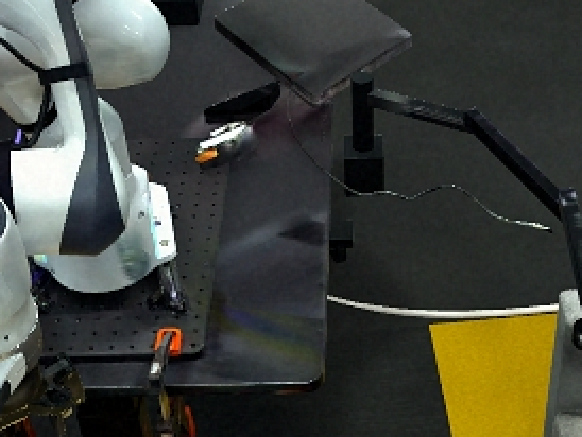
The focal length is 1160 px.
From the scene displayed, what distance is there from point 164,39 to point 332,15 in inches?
30.21

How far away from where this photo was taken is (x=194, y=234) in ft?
5.407

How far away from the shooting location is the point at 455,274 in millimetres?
2669

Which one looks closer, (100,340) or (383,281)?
(100,340)

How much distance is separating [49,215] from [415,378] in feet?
4.975

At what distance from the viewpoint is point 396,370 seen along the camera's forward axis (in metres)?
2.454

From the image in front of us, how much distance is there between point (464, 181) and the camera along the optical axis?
9.628 ft

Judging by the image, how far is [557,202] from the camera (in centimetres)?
144.2

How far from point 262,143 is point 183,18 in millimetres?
391

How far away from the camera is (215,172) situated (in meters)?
1.754

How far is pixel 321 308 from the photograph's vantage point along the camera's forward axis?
1536 millimetres

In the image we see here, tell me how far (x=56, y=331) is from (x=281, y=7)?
32.60 inches

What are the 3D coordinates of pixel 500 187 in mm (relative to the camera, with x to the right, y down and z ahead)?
(528, -78, 2906)

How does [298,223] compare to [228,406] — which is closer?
[298,223]

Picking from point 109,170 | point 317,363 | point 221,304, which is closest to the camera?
point 109,170

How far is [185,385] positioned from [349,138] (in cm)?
51.3

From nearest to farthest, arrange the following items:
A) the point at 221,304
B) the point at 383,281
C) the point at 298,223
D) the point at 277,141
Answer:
the point at 221,304 → the point at 298,223 → the point at 277,141 → the point at 383,281

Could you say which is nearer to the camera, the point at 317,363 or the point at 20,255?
the point at 20,255

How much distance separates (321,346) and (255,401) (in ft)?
3.154

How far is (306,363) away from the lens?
146.2 centimetres

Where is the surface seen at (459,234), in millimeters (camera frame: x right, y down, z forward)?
(406, 39, 2777)

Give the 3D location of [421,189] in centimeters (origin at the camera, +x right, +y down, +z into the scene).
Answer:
(32.9, -7.2, 291.8)

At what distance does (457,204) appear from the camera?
2.864 m
